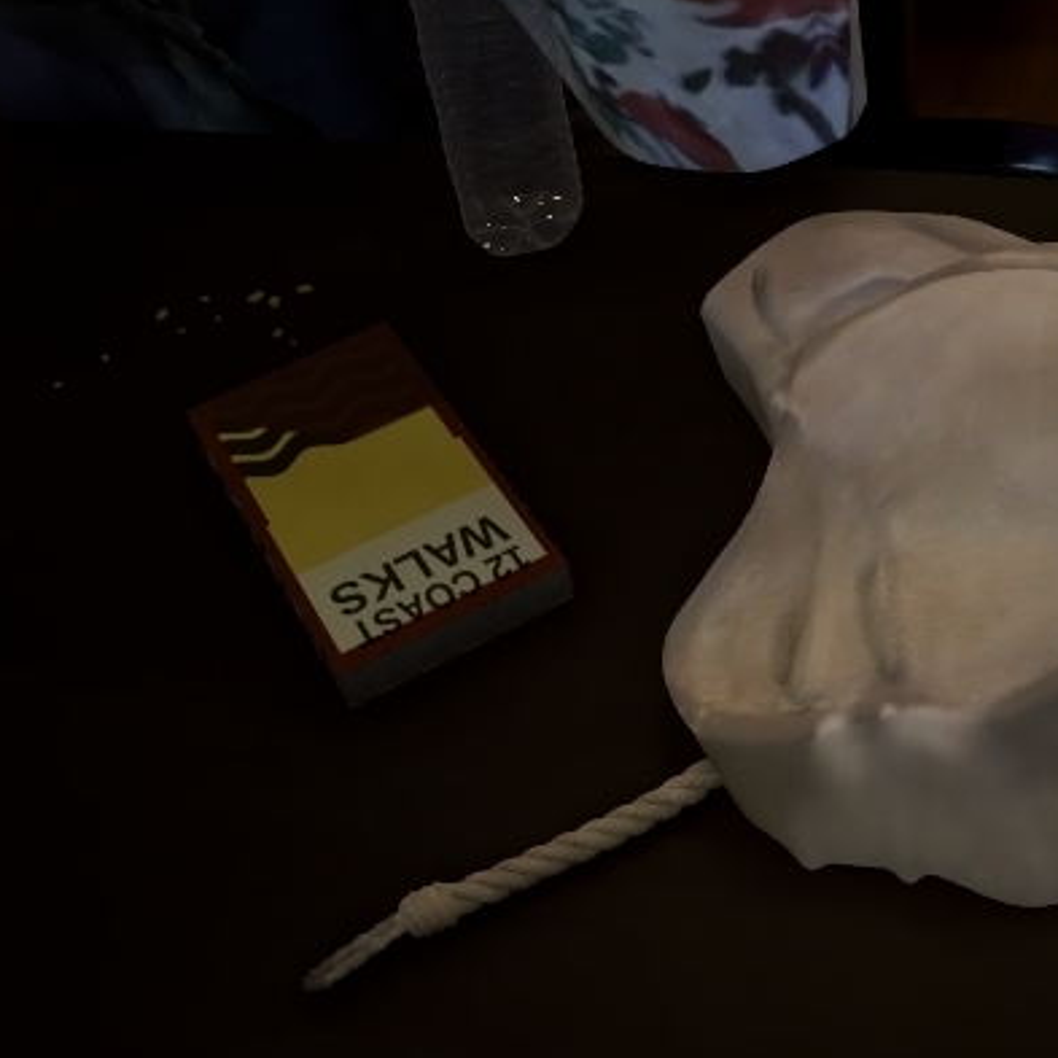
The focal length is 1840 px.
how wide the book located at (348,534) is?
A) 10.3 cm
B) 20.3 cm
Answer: A
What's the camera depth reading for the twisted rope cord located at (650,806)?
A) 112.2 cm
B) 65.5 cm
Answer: B
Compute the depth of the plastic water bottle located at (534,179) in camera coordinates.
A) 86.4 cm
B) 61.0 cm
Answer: A
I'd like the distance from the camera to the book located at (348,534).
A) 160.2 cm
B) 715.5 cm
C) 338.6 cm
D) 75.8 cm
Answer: D
